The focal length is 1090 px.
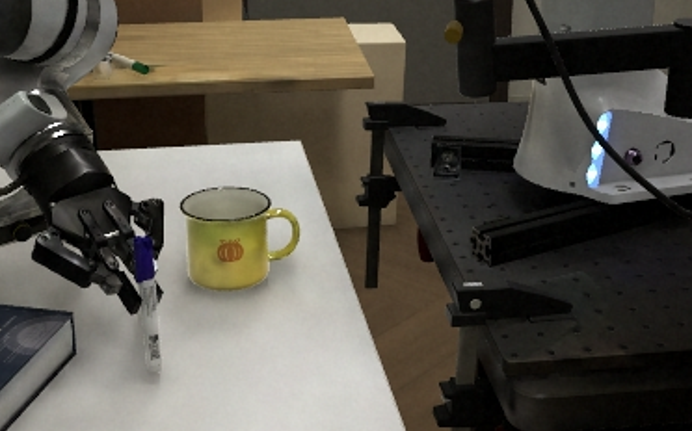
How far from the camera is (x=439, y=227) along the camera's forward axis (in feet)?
3.555

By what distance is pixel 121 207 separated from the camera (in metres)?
1.019

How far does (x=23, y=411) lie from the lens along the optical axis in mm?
952

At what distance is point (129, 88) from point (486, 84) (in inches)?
60.99

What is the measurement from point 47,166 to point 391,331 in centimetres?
164.0

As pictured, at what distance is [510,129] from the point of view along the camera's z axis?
53.54 inches

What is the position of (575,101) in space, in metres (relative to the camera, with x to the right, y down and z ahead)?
(0.139, -0.069, 0.658)

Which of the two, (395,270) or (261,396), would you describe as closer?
(261,396)

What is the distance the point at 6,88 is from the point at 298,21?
1.657 m

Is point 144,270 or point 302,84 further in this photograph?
point 302,84

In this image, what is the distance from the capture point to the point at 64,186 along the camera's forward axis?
38.86 inches

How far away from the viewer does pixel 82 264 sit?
0.960 meters

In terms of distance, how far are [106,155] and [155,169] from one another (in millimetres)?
100

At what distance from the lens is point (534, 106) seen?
1.085 metres

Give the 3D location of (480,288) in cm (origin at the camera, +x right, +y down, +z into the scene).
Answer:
(11.0, 6.0, 88.9)

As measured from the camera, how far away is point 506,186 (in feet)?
3.881

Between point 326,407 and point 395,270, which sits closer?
point 326,407
